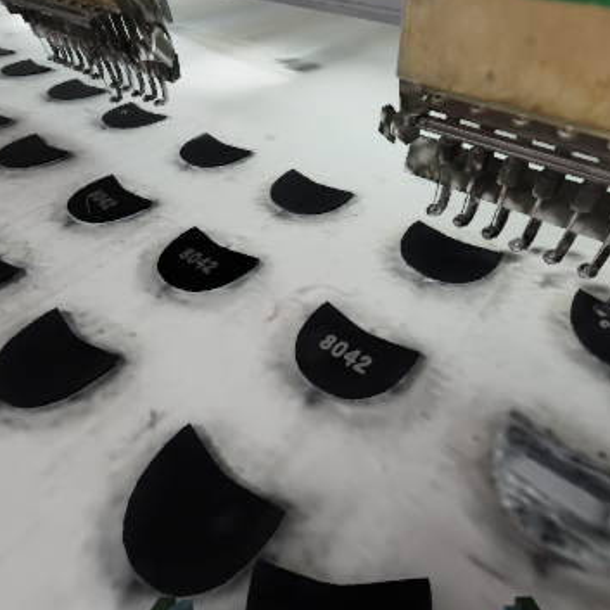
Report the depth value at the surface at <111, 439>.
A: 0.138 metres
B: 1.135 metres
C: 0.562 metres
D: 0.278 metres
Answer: A
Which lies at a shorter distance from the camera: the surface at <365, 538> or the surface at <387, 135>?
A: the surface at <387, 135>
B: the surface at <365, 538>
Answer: B
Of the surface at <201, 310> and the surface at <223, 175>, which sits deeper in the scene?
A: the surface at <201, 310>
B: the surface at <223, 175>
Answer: B
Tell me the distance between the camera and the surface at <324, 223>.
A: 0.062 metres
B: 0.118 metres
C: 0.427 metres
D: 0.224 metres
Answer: D
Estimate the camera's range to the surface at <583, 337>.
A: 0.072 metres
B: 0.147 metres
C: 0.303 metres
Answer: B
